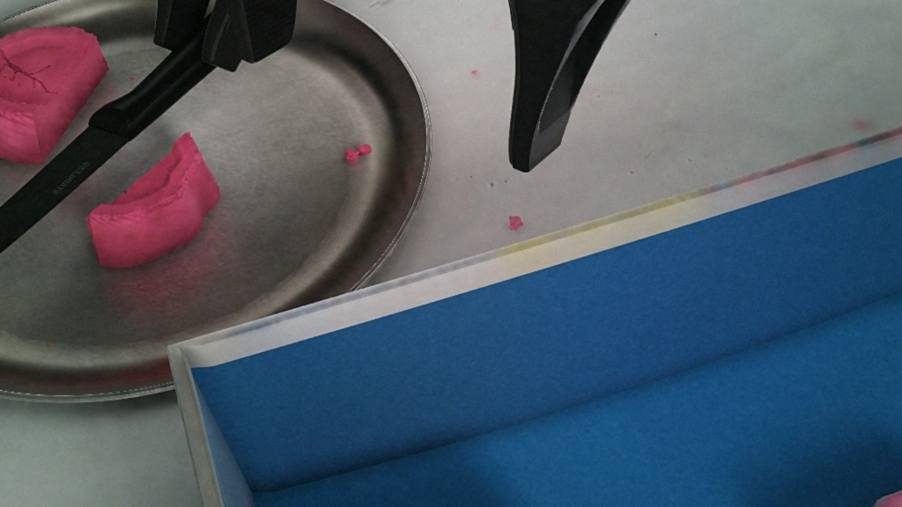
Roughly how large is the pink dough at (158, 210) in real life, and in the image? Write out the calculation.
Actual size ≈ 6.1 cm
Endpoints: (97, 262), (209, 168)
Size in the image = √((209 - 97)² + (262 - 168)²) = 146 px
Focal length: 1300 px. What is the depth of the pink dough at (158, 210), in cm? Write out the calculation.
Depth = focal length · actual size / size in the image = 1300 · 6.1 / 146 = 54.3 cm
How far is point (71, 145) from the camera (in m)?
0.54
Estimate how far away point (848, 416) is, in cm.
47.0
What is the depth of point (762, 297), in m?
0.47
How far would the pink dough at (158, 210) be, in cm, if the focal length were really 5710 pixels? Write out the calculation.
Depth = focal length · actual size / size in the image = 5710 · 6.1 / 146 = 238.6 cm
